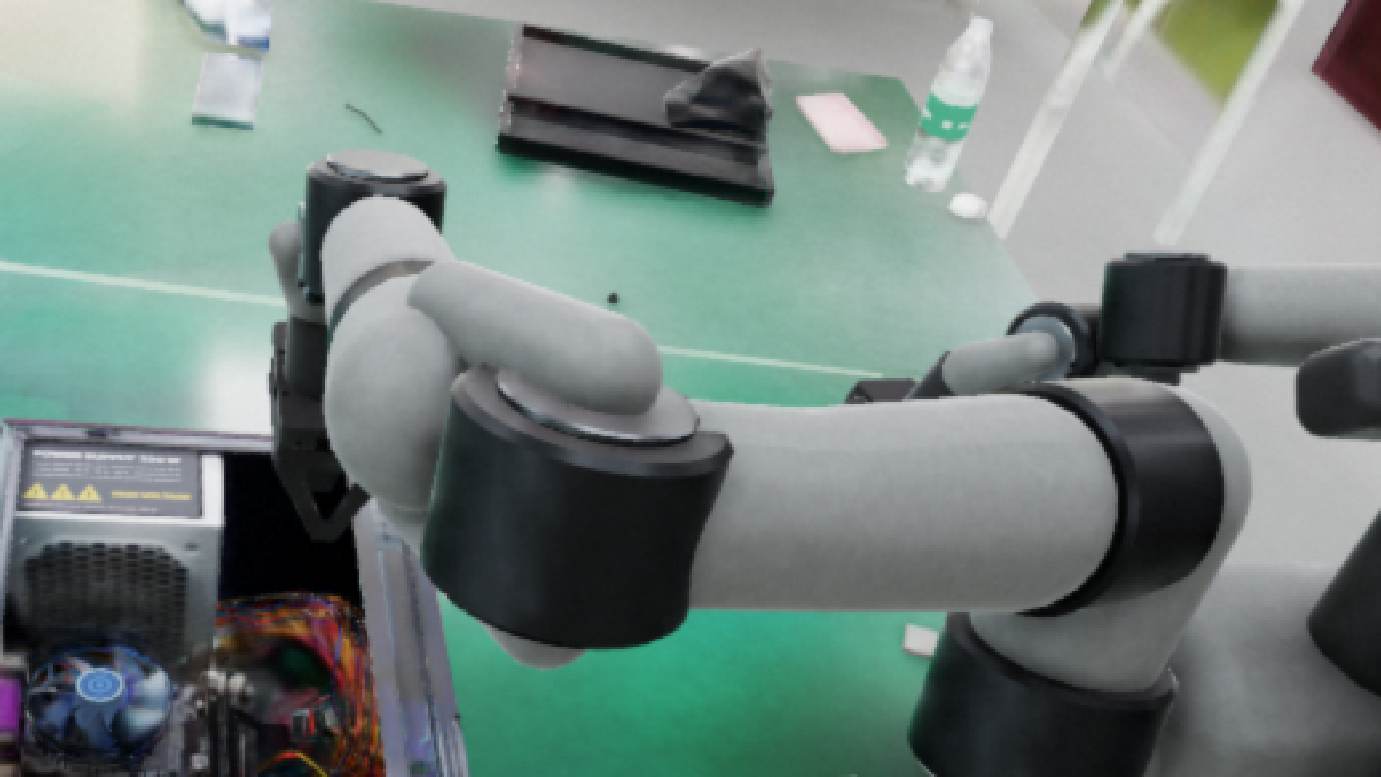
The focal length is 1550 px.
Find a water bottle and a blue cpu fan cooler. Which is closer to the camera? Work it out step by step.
Water bottle: pixel (956, 97), depth ≈ 192.7 cm
Blue cpu fan cooler: pixel (99, 695), depth ≈ 98.4 cm
Comparison: 98.4 < 192.7
Closer: blue cpu fan cooler
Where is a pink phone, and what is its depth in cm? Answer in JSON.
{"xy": [850, 123], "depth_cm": 210.8}
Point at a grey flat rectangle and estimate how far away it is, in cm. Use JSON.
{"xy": [222, 81], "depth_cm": 184.7}
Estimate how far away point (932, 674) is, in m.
0.65
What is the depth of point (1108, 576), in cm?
55.2
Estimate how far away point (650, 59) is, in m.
2.13
